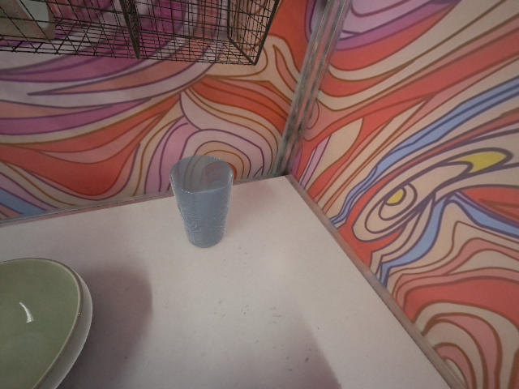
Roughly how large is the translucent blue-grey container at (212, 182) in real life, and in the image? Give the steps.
Real span ≈ 15.2 cm
Edges: (201, 154), (201, 247)
Span in pixels = 247 - 154 = 93 px
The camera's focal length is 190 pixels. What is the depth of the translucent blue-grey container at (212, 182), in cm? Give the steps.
Distance from the camera = focal length · real span / span in pixels = 190 · 15.2 / 93 = 31.1 cm
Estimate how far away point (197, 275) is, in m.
0.293
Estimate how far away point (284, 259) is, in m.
0.336
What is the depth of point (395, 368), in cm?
25.2
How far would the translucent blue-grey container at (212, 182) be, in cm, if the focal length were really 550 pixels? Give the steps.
Distance from the camera = focal length · real span / span in pixels = 550 · 15.2 / 93 = 89.9 cm
